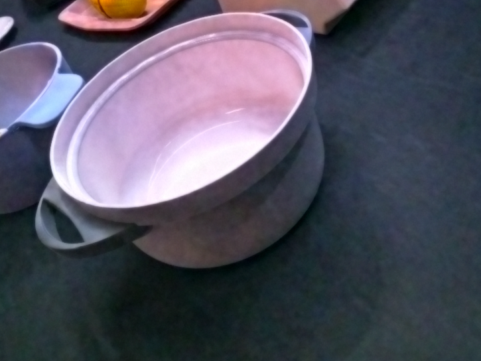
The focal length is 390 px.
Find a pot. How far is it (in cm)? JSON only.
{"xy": [180, 138], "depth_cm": 23.2}
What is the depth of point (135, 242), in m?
0.17
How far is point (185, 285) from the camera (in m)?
0.17
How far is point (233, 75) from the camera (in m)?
0.21
